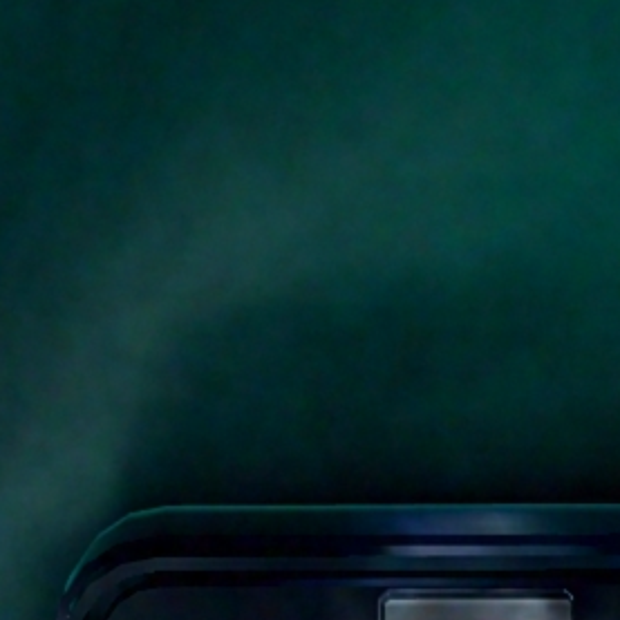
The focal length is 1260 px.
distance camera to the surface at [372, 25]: 7 centimetres
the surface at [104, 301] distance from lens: 8 centimetres
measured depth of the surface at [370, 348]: 8 centimetres
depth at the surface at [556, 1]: 7 centimetres
